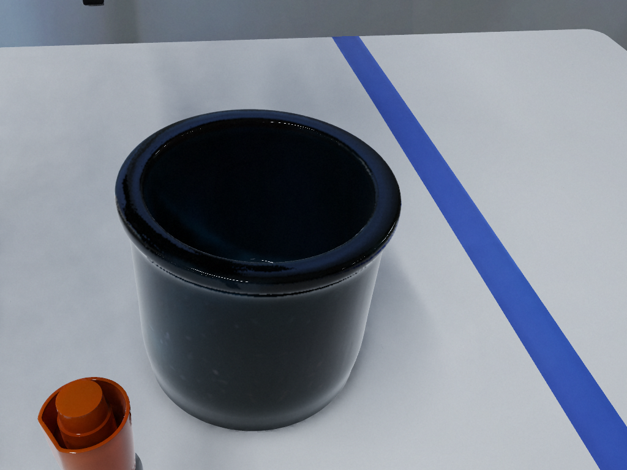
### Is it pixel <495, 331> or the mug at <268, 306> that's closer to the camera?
The mug at <268, 306>

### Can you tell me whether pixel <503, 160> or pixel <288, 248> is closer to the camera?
Pixel <288, 248>

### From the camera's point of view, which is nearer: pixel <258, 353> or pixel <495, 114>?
Pixel <258, 353>

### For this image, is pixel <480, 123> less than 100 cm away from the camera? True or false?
True

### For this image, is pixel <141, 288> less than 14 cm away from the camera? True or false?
False

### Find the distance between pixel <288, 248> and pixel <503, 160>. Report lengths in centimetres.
19.1 cm

